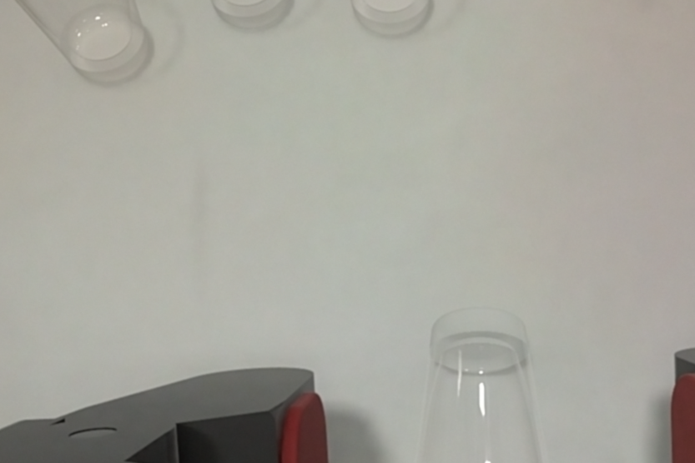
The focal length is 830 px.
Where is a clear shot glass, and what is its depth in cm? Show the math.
Position in the image: (485, 380)
Edge pixels: (422, 411), (538, 411)
Size in the image = 538 - 422 = 116 px
True size: about 2.7 cm
Depth = focal length * true size / size in the image = 830 * 2.7 / 116 = 19.3 cm
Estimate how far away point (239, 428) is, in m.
0.125
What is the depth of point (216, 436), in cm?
12.4
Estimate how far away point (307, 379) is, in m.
0.155
